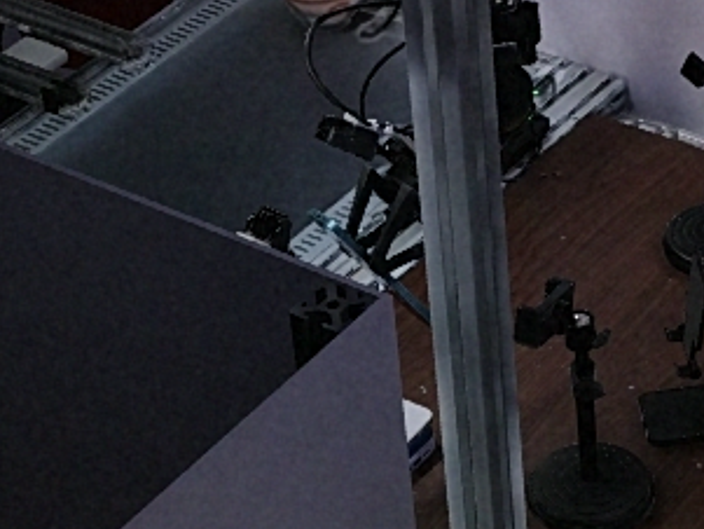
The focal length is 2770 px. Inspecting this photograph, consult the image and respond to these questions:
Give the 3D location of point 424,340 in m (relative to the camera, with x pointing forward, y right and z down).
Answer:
(2.648, 0.069, 0.073)

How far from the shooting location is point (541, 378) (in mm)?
2585

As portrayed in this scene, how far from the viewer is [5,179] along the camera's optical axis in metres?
1.41

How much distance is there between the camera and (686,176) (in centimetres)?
282.5

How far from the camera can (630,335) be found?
2623mm

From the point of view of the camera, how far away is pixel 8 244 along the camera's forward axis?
4.733 feet

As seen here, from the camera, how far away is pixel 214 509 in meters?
1.21

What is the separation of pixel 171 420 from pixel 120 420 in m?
0.04

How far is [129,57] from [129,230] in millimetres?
1728

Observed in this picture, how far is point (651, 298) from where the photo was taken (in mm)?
2667

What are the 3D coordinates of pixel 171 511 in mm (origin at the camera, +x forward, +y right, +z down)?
(1184, -76, 105)

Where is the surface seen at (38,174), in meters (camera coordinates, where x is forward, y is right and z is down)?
(1.392, -0.156, -0.045)

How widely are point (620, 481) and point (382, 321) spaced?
118.7 centimetres

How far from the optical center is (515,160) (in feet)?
9.40

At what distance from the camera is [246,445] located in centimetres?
121.5
